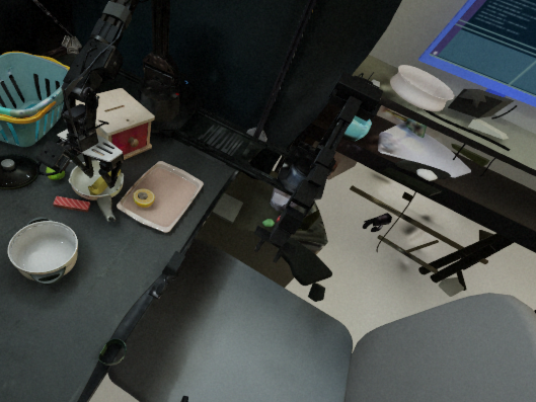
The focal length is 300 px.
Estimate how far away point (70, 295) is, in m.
0.594
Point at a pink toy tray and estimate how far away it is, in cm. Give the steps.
Pixel: (162, 213)
Edge pixels: (137, 180), (184, 211)
Size in the image = sqrt((184 - 137)^2 + (211 - 180)^2) = 56 px
Actual size: about 15.2 cm
Distance = focal length * actual size / size in the image = 300 * 15.2 / 56 = 81.4 cm
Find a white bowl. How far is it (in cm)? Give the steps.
Pixel: (433, 88)
Edge pixels: (397, 73), (444, 104)
Size in the image = sqrt((444 - 397)^2 + (104 - 73)^2) = 56 px
Actual size: about 19.9 cm
Distance = focal length * actual size / size in the image = 300 * 19.9 / 56 = 106.6 cm
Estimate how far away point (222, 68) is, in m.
0.992
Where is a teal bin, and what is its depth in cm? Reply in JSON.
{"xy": [6, 127], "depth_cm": 71.8}
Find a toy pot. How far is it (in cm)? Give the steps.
Pixel: (41, 252)
Edge pixels: (23, 227), (67, 272)
Size in the image = sqrt((67 - 23)^2 + (272 - 227)^2) = 63 px
Actual size: about 12.2 cm
Distance = focal length * actual size / size in the image = 300 * 12.2 / 63 = 58.1 cm
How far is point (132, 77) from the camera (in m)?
1.080
